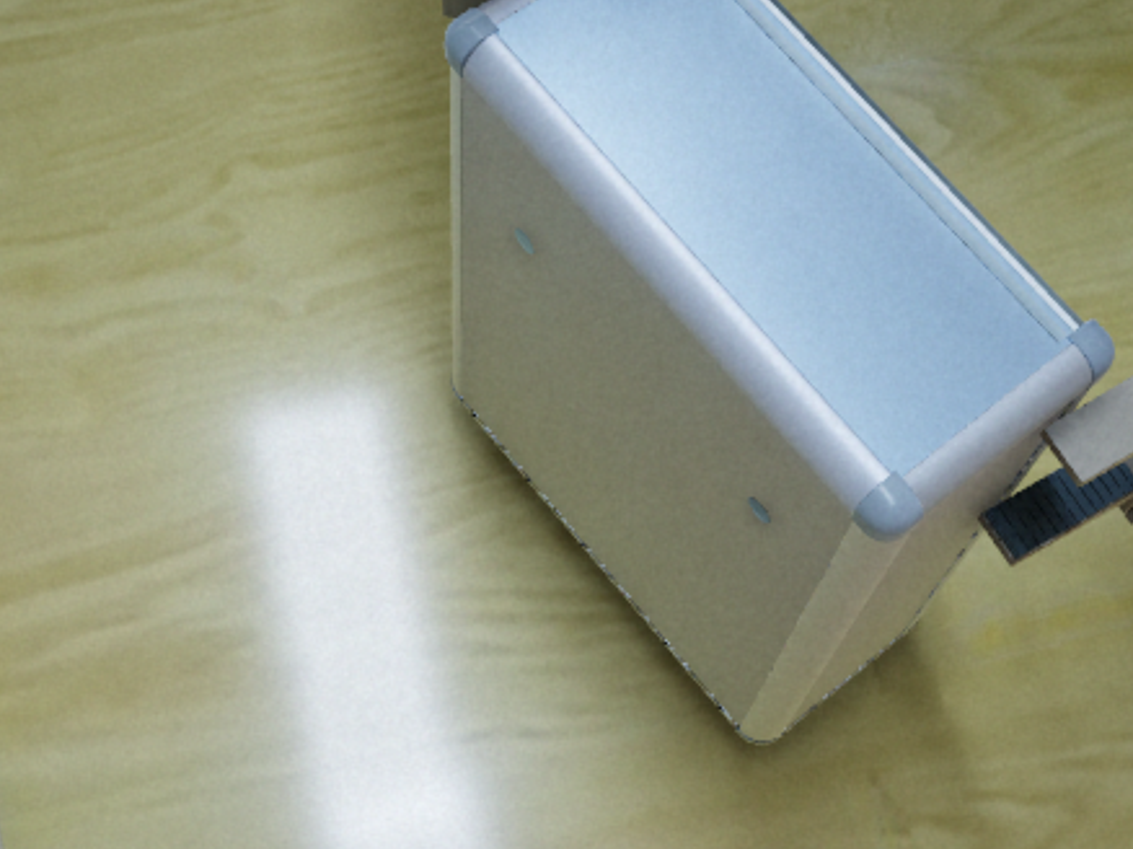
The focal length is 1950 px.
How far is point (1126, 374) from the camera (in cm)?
92.3
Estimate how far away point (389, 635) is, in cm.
82.5
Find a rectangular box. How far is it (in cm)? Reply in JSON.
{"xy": [684, 229], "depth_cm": 58.2}
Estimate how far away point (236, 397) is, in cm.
85.6
